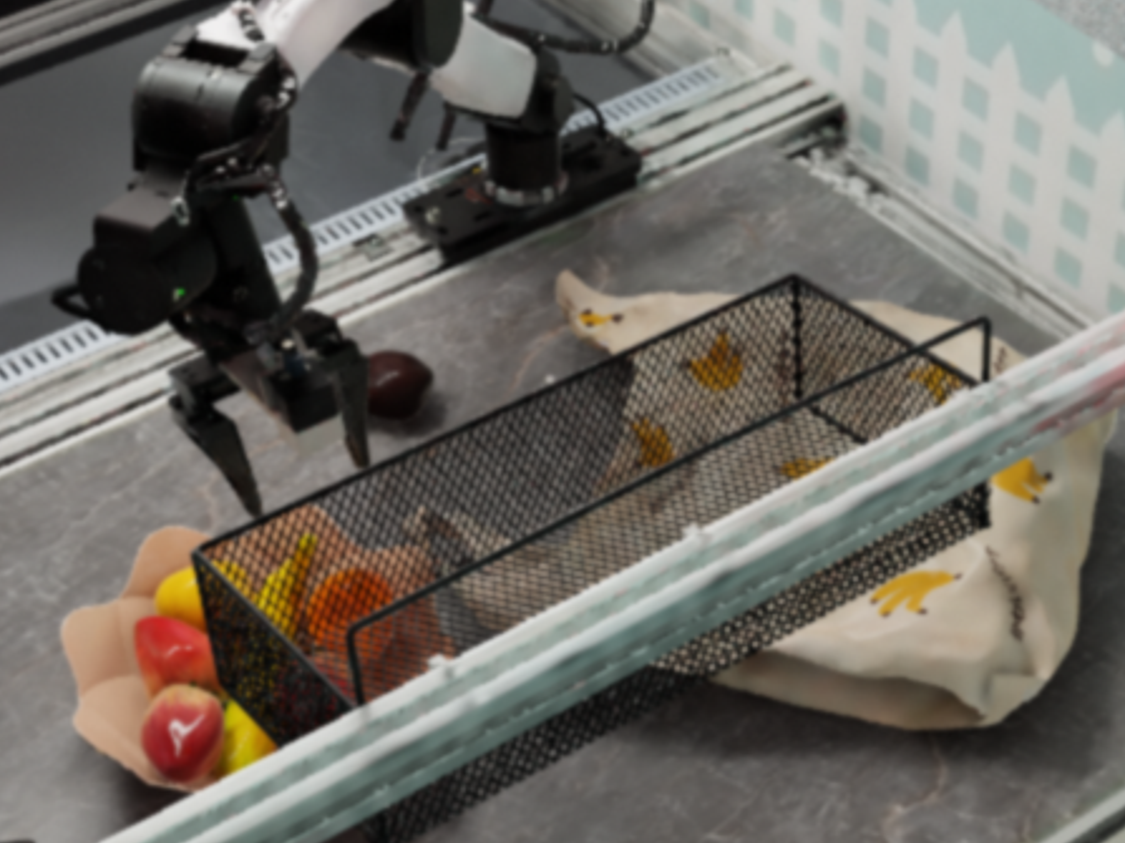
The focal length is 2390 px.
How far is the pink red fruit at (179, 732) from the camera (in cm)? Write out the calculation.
True size ≈ 5.2 cm
Opposite edges: (140, 732), (223, 732)
Size in pixels = 223 − 140 = 83 px
Distance from the camera = focal length × true size / size in pixels = 2390 × 5.2 / 83 = 149.7 cm
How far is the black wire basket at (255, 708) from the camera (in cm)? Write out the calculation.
True size ≈ 38.0 cm
Opposite edges: (214, 658), (901, 334)
Size in pixels = √((901 − 214)² + (658 − 334)²) = 760 px
Distance from the camera = focal length × true size / size in pixels = 2390 × 38.0 / 760 = 119.5 cm
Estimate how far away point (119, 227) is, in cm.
136.7
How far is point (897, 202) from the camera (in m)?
2.048
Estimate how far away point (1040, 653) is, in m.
1.544
